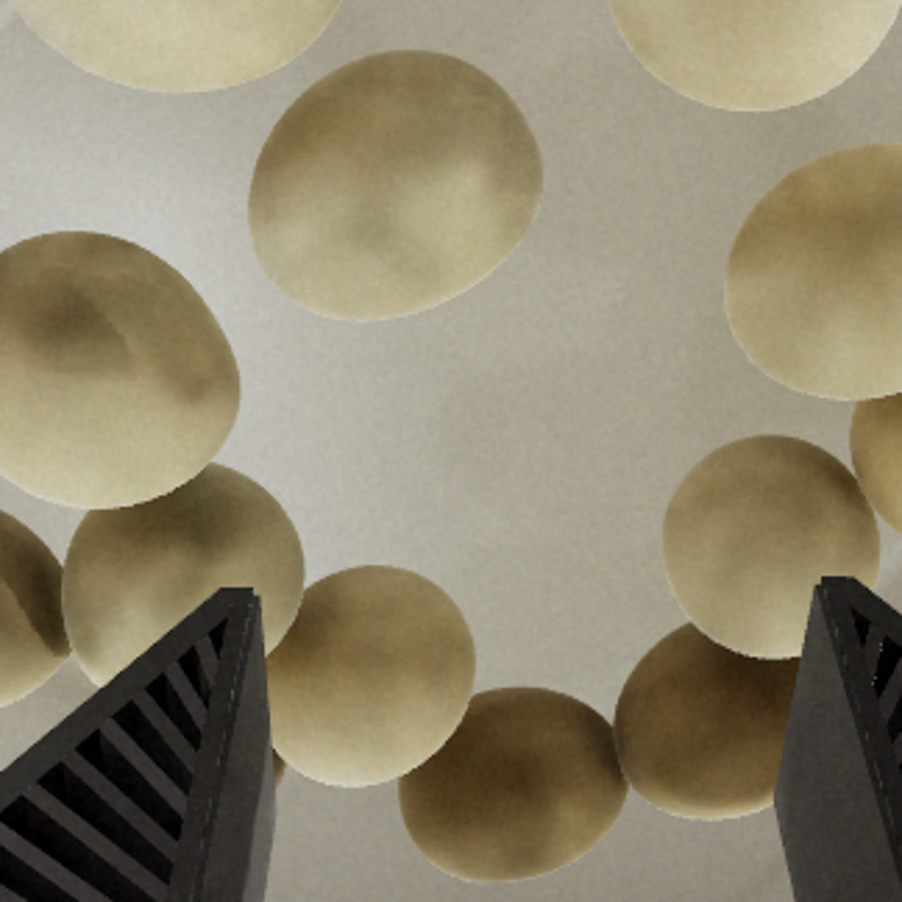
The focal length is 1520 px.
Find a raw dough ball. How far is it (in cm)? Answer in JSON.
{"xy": [368, 137], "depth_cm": 14.9}
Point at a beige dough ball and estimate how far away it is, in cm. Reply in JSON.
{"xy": [736, 516], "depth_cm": 18.6}
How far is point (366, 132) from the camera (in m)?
0.15
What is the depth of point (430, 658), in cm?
19.5
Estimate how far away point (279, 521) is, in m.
0.19
